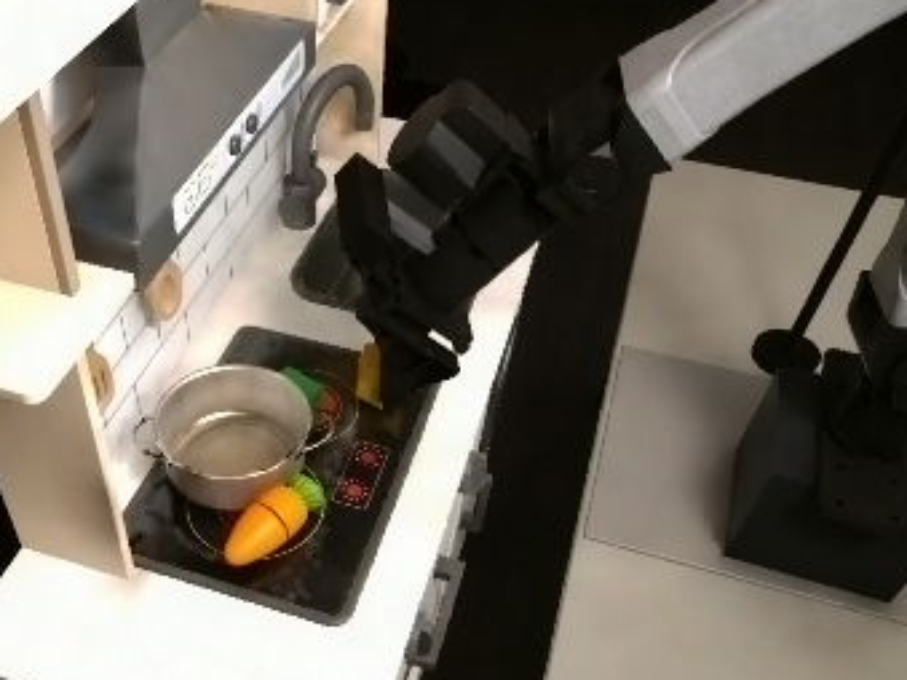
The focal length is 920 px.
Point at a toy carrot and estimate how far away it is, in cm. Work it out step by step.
Location: (260, 539)
Edge pixels: (227, 564), (275, 517)
Apparent span = √((275 − 227)² + (564 − 517)²) = 67 px
Physical span ≈ 4.8 cm
Distance from the camera = focal length × physical span / apparent span = 920 × 4.8 / 67 = 65.9 cm
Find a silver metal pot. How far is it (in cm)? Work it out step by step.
Location: (207, 421)
Edge pixels: (176, 489), (288, 377)
Apparent span = √((288 − 176)² + (489 − 377)²) = 158 px
Physical span ≈ 12.5 cm
Distance from the camera = focal length × physical span / apparent span = 920 × 12.5 / 158 = 72.8 cm
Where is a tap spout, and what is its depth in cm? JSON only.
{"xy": [303, 137], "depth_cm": 88.7}
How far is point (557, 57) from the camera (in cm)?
240.4
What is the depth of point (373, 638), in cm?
64.4
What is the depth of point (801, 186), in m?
1.243
